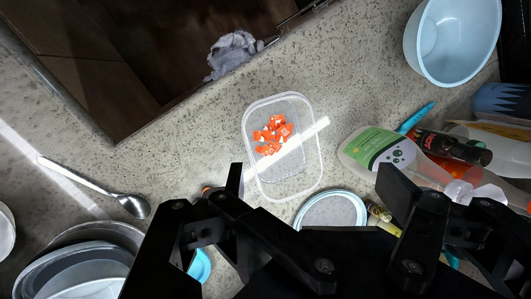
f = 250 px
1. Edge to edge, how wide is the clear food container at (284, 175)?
In reality, the clear food container at (284, 175) is 13.0cm wide.
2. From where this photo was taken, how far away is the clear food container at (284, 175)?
From the viewpoint of this photo, the clear food container at (284, 175) is 51.3cm away.
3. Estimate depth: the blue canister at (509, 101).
The blue canister at (509, 101) appears at a camera distance of 52.8cm.
